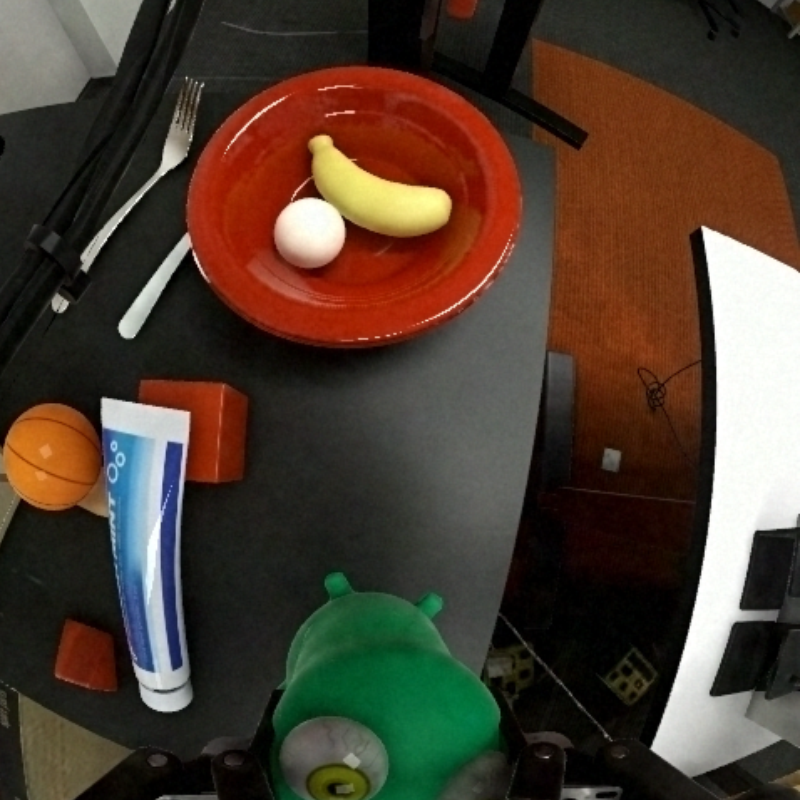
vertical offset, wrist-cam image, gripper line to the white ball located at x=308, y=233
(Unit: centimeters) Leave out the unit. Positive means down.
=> -19.6
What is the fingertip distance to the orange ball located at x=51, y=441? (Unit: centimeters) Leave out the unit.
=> 20.0
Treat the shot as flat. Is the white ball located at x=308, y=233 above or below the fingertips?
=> above
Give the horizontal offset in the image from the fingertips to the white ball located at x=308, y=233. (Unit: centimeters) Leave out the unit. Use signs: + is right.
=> -3.7
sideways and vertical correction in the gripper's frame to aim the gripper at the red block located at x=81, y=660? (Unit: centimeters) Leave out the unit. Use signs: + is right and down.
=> -18.2, 4.9
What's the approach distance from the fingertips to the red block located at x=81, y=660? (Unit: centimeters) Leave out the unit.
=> 7.9
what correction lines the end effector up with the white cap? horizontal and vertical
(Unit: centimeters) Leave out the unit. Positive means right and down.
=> -12.5, 6.2
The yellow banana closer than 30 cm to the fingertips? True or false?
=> true
